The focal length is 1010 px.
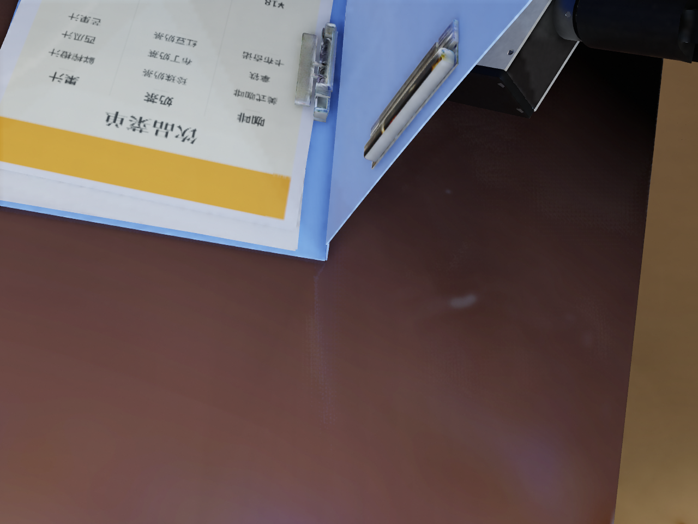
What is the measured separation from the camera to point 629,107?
2.644ft

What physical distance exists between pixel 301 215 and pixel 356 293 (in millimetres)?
67

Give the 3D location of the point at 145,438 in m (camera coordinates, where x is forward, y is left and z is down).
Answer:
(0.572, 0.116, 0.100)

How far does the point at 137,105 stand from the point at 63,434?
9.58 inches

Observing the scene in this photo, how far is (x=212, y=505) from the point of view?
0.559 m

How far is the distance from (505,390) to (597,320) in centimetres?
9.3

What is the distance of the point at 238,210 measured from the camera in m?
0.665

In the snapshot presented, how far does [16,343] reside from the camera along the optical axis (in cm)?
58.6

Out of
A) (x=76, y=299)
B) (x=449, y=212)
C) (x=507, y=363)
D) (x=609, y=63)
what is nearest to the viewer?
(x=76, y=299)

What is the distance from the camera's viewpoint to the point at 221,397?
1.953 ft

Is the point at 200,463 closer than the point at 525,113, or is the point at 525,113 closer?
the point at 200,463

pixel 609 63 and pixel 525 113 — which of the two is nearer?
pixel 525 113

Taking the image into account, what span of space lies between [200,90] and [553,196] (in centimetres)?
26.7

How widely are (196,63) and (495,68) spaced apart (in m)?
0.227

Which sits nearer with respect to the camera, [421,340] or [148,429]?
[148,429]

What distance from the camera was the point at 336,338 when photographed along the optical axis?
0.633 meters

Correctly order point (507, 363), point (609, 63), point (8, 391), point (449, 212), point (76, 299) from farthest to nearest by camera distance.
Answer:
1. point (609, 63)
2. point (449, 212)
3. point (507, 363)
4. point (76, 299)
5. point (8, 391)

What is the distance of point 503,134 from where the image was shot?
0.761 metres

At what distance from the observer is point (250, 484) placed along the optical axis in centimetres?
57.0

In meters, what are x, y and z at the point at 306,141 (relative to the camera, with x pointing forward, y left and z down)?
(0.709, 0.030, -0.085)

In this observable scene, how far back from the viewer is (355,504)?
0.577 metres

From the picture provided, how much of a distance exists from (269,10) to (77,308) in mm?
295

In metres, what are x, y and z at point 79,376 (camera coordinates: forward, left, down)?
(0.584, 0.156, 0.066)
